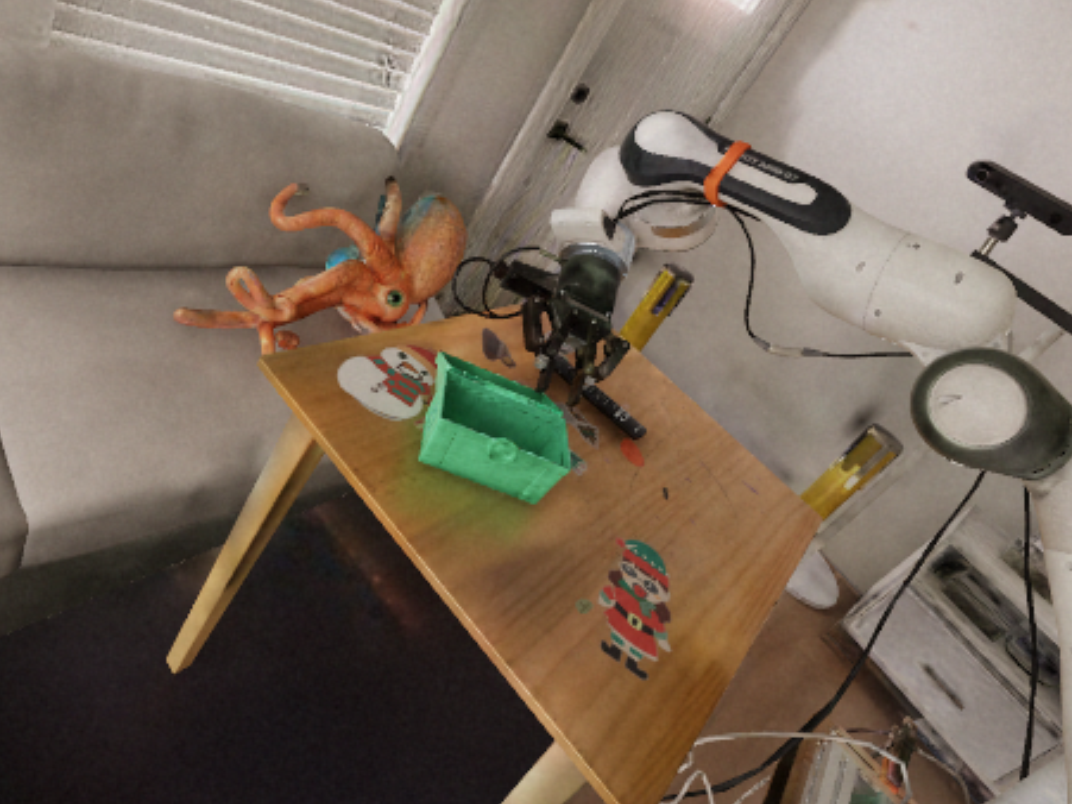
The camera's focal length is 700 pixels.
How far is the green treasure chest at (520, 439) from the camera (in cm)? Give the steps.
Real size: about 14.6 cm
Opposite edges: (430, 406), (570, 458)
Size in the image = sqrt((570 - 430)^2 + (458 - 406)^2) = 149 px
Distance from the camera = focal length * real size / size in the image = 700 * 14.6 / 149 = 68.6 cm
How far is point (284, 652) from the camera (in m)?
1.00
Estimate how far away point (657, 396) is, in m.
1.02
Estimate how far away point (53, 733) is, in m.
0.80
